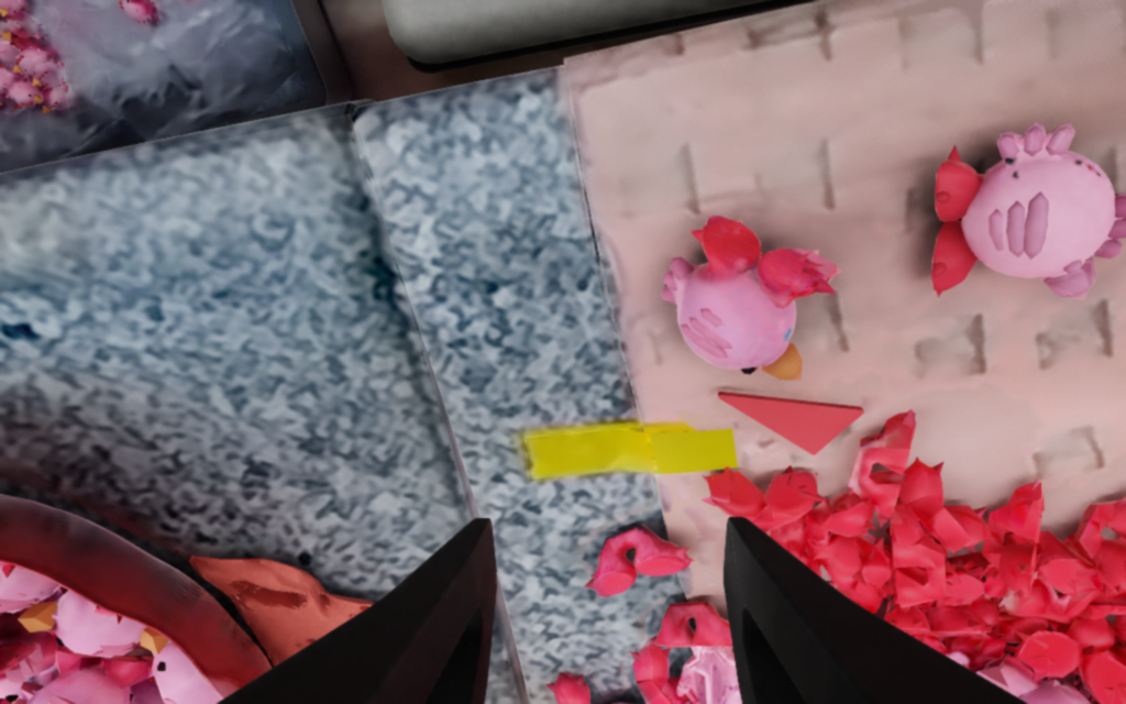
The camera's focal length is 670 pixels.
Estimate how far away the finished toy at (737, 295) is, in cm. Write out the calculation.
Actual size ~ 3.2 cm
Edge pixels: (671, 269), (796, 319)
Size in pixels = sqrt((796 - 671)**2 + (319 - 269)**2) = 135 px
Depth = focal length * actual size / size in pixels = 670 * 3.2 / 135 = 15.9 cm
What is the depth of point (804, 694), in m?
0.07
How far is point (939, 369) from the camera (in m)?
0.19
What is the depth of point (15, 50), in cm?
80.2
